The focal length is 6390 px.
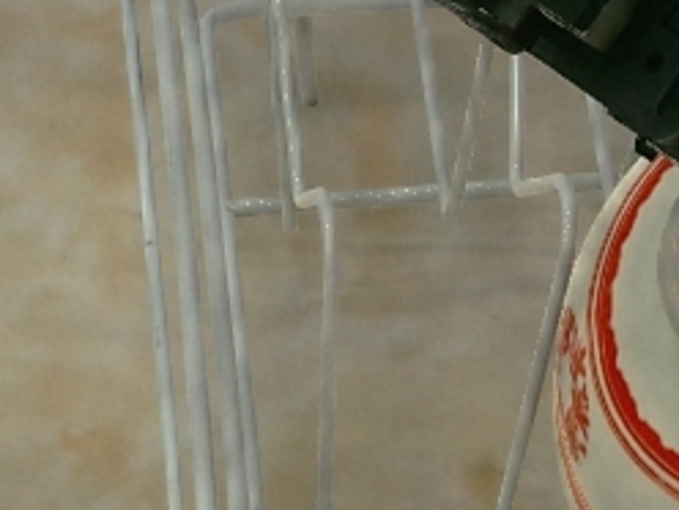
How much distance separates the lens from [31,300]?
122.3 centimetres

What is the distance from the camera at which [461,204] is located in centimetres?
118.5

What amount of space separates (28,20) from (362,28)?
0.222 feet

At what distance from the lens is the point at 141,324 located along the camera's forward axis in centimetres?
121.6

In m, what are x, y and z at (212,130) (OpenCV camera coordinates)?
(-0.024, -0.024, 1.218)

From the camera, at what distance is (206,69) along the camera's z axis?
1.232 metres

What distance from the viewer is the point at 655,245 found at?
1076mm

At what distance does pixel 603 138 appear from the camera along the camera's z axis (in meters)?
1.207

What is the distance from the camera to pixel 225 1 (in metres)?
1.293

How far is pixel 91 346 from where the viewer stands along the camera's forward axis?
47.72 inches

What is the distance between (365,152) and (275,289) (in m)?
0.044

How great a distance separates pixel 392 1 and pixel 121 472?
0.399 ft

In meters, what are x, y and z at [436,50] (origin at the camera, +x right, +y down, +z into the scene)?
(0.019, -0.041, 1.277)

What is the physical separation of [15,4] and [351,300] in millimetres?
118

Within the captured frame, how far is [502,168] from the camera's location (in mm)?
1248

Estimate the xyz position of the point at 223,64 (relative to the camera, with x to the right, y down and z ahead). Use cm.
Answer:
(-2.3, -3.8, 127.7)
